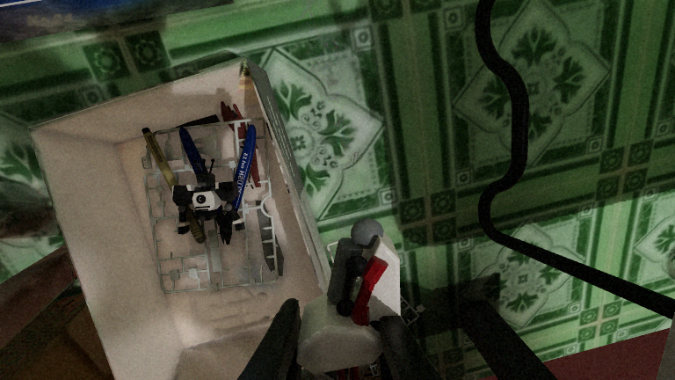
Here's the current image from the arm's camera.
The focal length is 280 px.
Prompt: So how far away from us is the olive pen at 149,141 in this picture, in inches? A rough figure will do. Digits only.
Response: 11

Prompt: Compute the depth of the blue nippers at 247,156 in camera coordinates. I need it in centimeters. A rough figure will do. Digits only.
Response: 30

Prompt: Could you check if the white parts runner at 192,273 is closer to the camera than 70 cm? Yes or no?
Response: yes

